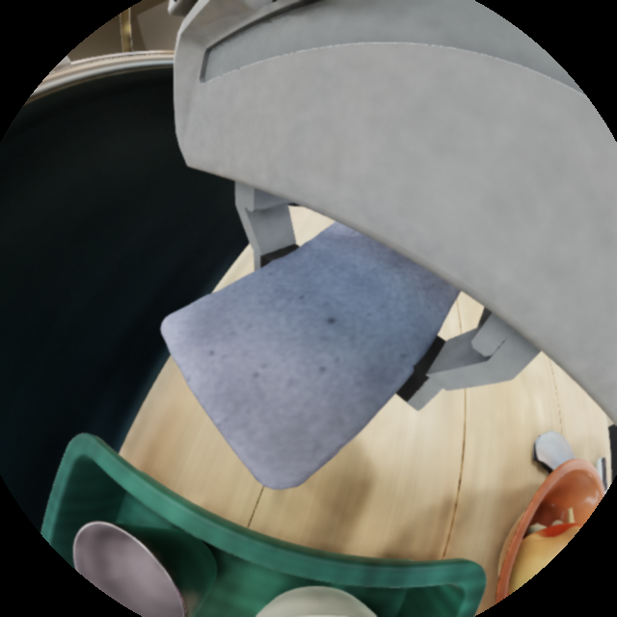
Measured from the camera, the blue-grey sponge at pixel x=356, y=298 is 73 mm away.
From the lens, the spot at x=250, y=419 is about 51 mm away.
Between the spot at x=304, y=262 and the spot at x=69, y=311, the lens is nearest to the spot at x=304, y=262.
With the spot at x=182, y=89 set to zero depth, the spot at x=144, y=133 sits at 213 mm.
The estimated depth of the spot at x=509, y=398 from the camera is 176 mm.
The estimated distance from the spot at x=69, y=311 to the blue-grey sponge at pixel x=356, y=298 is 393 mm.
